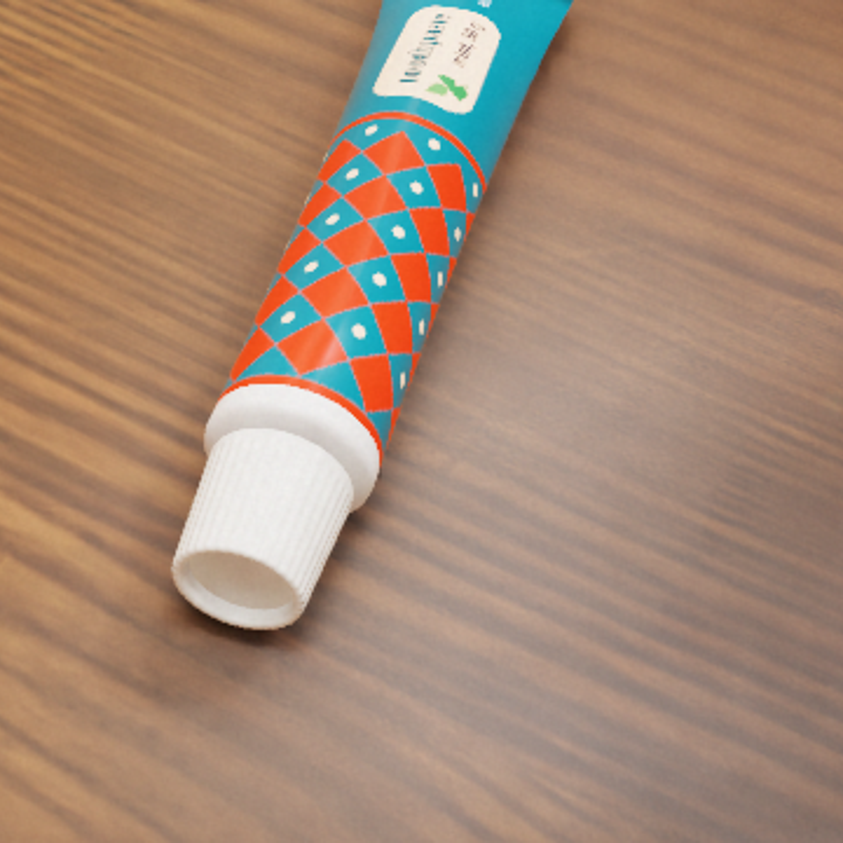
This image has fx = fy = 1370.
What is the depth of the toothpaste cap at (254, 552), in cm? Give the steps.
Physical span ~ 2.3 cm
Edges: (230, 625), (295, 435)
Apparent span = sqrt((295 - 230)**2 + (625 - 435)**2) = 201 px
Depth = focal length * physical span / apparent span = 1370 * 2.3 / 201 = 15.7 cm
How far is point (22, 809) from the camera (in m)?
0.147
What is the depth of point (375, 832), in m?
0.151
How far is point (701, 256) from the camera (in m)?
0.220
